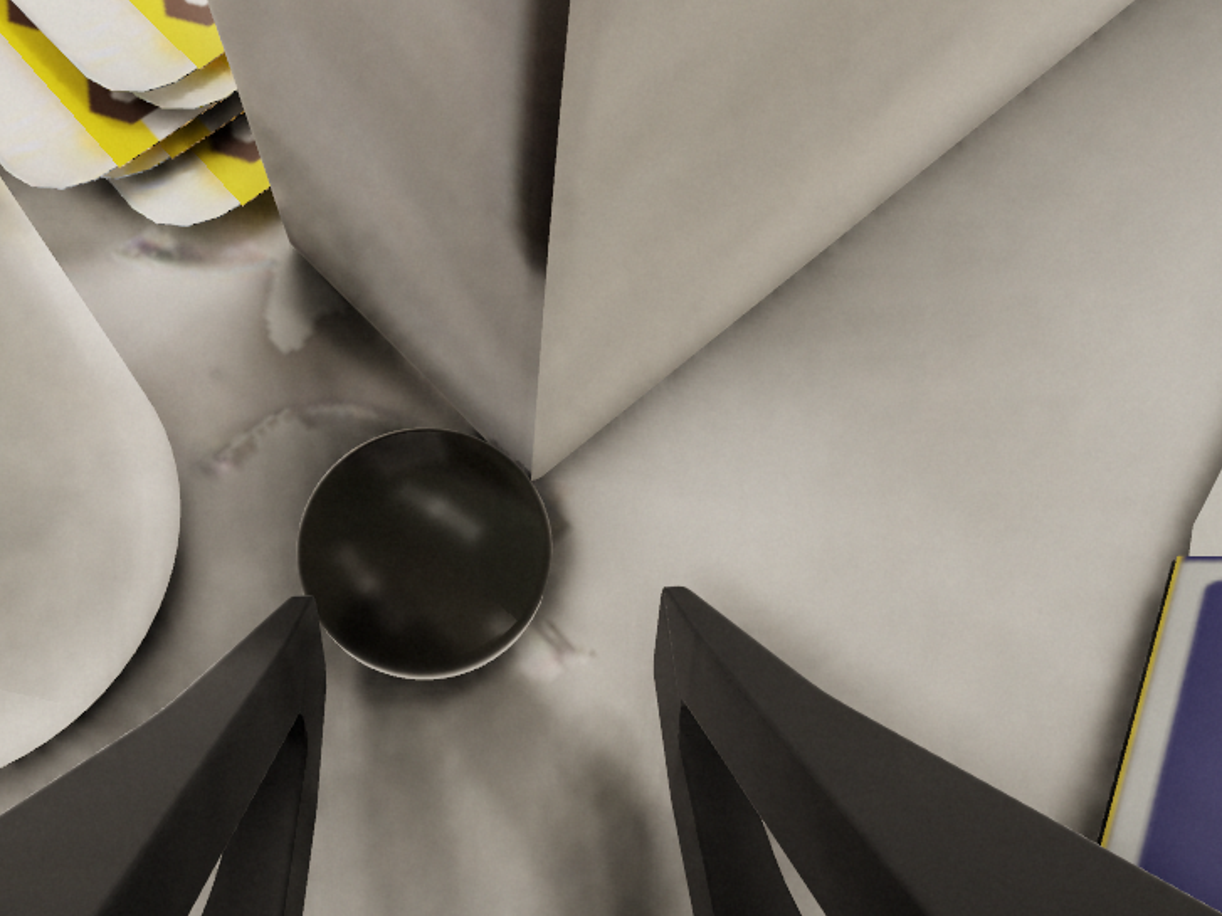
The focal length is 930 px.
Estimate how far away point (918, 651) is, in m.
0.136
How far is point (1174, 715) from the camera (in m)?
0.119
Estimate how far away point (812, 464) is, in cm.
14.4
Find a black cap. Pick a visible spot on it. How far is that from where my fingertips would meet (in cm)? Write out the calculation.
Where the fingertips would meet: pixel (489, 629), depth ≈ 11.8 cm
Black cap: pixel (447, 536), depth ≈ 13.0 cm
Forward = object depth - fingertip depth = 13.0 - 11.8 = 1.2 cm
Right of the fingertips ≈ -0.6 cm
Down from the fingertips ≈ -1.1 cm
Straight-line distance = √(forward² + right² + down²) = √(1.2² + (-0.6)² + (-1.1)²) = 1.7 cm
